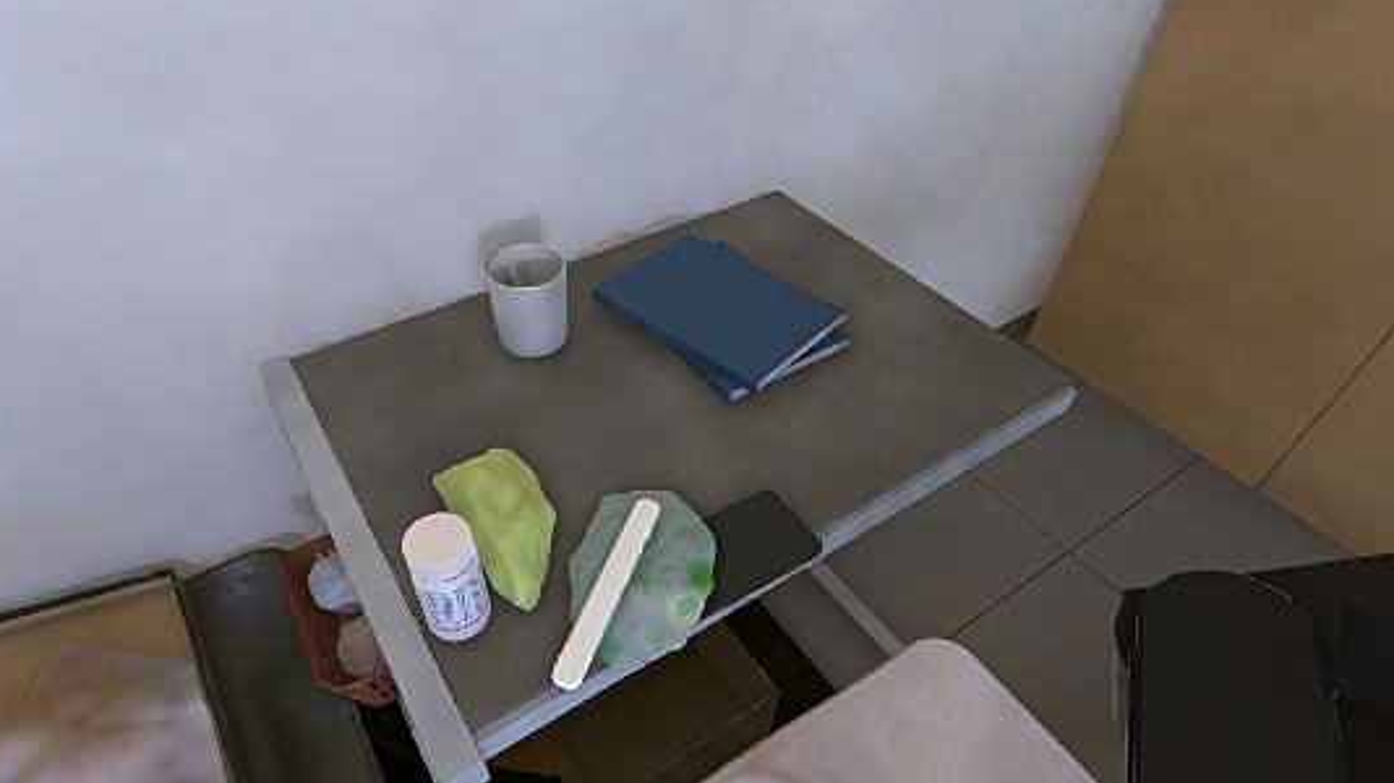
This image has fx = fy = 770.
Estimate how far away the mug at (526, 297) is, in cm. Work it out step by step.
Physical size ≈ 11.1 cm
Opposite edges: (526, 243), (526, 357)
Size in the image = 357 - 243 = 114 px
Depth = focal length × physical size / size in the image = 770 × 11.1 / 114 = 75.0 cm
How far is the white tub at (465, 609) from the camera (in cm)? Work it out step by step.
Physical size ≈ 4.3 cm
Opposite edges: (423, 610), (486, 590)
Size in the image = √((486 - 423)² + (610 - 590)²) = 66 px
Depth = focal length × physical size / size in the image = 770 × 4.3 / 66 = 50.2 cm
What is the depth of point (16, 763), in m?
0.632
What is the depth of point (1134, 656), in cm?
42.9
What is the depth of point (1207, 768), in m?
0.371
